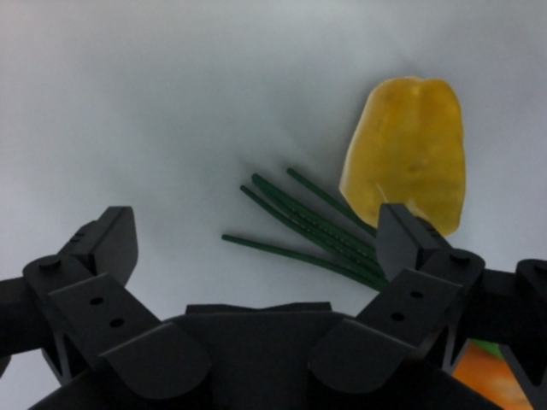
horizontal and vertical TCP correction for the yellow bell pepper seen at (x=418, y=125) (millimetres; use signs: + is left and up): [-87, 18]
offset from gripper axis to point (x=350, y=254) (millimetres; use signs: + is left and up): [-65, -80]
three-part TCP move to point (x=349, y=116) (millimetres; use signs: + is left and up and forward): [-60, 14, 134]
the green onion seen at (x=262, y=184) depth estimate (millimetres): 278
